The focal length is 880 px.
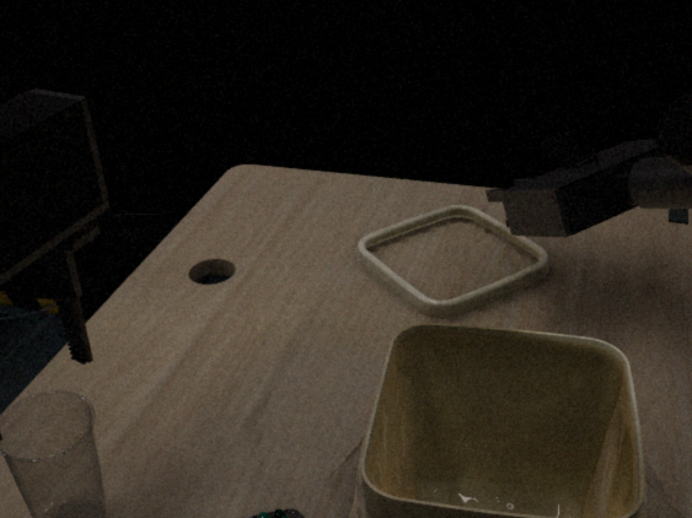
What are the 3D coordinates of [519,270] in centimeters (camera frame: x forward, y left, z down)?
(90.8, -18.0, 1.2)

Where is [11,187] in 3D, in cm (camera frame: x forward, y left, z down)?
(49.6, 18.8, -4.1)

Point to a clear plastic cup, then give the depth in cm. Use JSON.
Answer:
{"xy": [38, 430], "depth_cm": 63.5}

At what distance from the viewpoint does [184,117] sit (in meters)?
2.04

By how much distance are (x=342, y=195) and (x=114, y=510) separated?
0.52 m

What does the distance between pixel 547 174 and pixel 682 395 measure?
229mm

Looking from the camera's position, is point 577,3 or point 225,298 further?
point 577,3

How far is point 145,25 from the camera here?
1.93 m

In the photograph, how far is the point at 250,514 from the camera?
648 mm

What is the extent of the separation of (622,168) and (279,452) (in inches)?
14.87

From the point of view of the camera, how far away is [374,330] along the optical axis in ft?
2.73

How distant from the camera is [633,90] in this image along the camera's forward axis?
5.680 ft

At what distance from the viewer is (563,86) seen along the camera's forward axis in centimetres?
176.0

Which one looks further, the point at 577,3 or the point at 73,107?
the point at 577,3

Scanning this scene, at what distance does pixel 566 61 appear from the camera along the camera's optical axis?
1.73 m

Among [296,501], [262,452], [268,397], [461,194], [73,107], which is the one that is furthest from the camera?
[461,194]

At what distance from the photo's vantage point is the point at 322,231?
1.00 metres

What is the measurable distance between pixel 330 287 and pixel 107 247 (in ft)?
4.65
